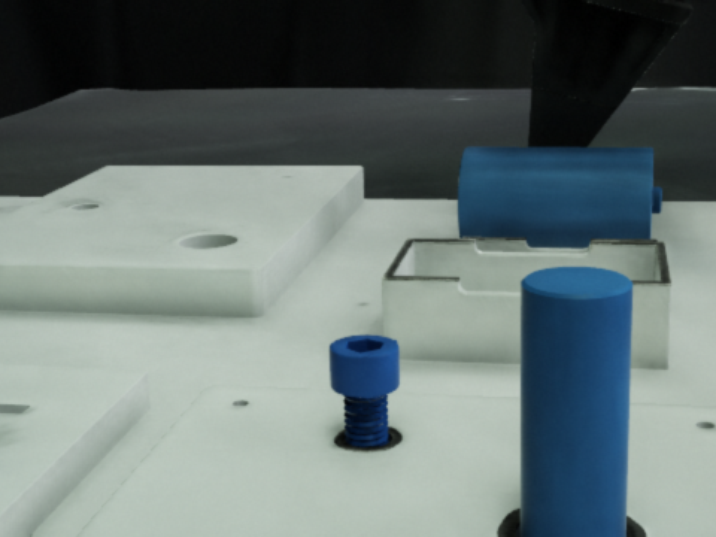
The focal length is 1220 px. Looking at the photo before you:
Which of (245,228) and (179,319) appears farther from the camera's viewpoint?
(245,228)

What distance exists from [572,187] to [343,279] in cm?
7.4

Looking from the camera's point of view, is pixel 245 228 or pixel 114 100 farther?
pixel 114 100

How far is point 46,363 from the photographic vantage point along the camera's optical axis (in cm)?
30.0

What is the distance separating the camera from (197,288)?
332 millimetres

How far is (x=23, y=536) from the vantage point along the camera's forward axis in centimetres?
21.0

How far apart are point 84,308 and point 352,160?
0.27m

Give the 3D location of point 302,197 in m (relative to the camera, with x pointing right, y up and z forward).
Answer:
(-0.019, 0.024, 0.415)

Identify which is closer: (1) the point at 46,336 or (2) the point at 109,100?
(1) the point at 46,336

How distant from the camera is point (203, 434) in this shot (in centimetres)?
23.1

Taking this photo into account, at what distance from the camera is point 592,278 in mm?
180

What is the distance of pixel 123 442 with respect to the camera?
25.1 centimetres

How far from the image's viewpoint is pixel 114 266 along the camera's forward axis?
0.34 meters

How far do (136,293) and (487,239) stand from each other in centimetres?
10.1

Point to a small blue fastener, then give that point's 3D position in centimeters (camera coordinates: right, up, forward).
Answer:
[355,369], at (0.0, -1.8, 21.7)

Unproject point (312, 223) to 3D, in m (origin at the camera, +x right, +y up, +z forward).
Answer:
(-0.014, 0.014, 0.386)

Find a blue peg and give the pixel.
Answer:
[566, 370]

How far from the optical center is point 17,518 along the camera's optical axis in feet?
0.68

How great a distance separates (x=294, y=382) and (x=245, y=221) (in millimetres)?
111
